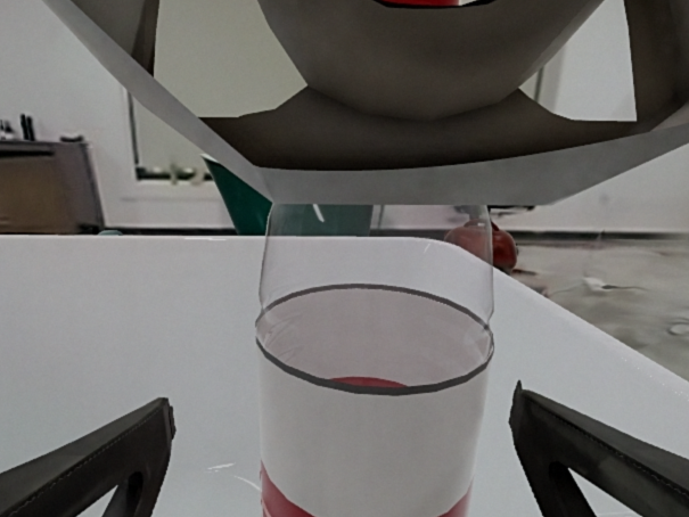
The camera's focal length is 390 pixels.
Okay, pixel (649, 14) versus pixel (485, 411): which one's closer to the camera?
Answer:
Pixel (649, 14)
the depth at pixel (375, 40)?
Answer:
Approximately 1.7 centimetres
How far is pixel (615, 379) from where the picture was taken?
Answer:
Approximately 36.9 centimetres
Let me know the depth of pixel (543, 314).
Answer:
Approximately 47.9 centimetres
Distance between pixel (375, 40) and pixel (649, 14) please
Answer:
Approximately 2.2 centimetres
Please report the distance between the lens and pixel (614, 154).
Answer:
Approximately 1.6 centimetres
the depth at pixel (439, 491)?
Answer:
Approximately 9.2 centimetres
